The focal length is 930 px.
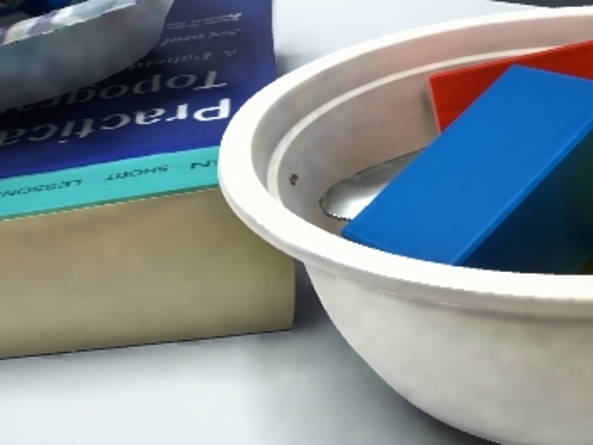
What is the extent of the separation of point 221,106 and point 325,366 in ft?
0.286

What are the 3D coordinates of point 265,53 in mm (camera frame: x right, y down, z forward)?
(-10, -58, 319)

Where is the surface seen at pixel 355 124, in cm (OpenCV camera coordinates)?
(1.7, -2.8, 26.5)

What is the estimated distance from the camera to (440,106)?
0.245 m

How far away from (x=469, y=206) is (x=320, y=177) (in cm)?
7.4

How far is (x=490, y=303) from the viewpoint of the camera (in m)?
0.153

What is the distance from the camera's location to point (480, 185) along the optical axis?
18.6cm

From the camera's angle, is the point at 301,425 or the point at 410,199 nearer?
the point at 410,199

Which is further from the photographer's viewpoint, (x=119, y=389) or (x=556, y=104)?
(x=119, y=389)

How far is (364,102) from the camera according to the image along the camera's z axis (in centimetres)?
26.6

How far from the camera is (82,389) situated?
0.247 metres

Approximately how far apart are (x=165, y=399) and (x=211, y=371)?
0.015m

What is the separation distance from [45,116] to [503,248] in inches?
6.73

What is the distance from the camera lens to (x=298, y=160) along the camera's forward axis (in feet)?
0.795

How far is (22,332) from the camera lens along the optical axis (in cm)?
25.8

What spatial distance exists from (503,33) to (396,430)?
12.3 centimetres

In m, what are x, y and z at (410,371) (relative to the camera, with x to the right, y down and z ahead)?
(0.023, 0.030, 0.194)

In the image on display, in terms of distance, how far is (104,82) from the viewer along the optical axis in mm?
316

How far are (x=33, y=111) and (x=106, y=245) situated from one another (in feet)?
0.262

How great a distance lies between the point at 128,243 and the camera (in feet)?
0.803
